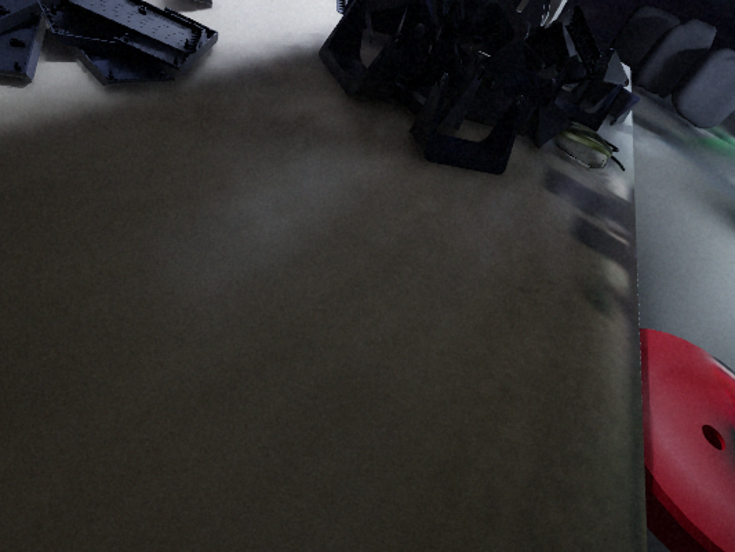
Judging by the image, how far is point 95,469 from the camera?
0.769ft

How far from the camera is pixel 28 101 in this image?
1.344 feet

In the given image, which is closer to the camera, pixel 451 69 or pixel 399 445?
pixel 399 445

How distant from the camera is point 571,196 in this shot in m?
0.653

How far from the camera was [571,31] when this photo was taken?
85.6cm

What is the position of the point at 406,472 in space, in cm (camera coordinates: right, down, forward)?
(2.6, 13.1, 28.1)

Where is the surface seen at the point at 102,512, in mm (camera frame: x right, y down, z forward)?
(-133, 120, 223)

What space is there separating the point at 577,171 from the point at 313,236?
1.811 feet

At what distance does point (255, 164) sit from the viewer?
0.453 metres

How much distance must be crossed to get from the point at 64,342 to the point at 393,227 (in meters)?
0.298

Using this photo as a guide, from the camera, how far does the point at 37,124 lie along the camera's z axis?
393 mm

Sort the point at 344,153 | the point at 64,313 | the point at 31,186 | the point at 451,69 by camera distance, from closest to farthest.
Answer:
1. the point at 64,313
2. the point at 31,186
3. the point at 344,153
4. the point at 451,69

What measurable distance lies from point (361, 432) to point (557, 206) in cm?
48.2

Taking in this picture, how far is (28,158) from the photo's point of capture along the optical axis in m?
0.364

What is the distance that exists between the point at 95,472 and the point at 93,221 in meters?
0.194

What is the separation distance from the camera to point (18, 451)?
23.0cm

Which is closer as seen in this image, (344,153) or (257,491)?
(257,491)

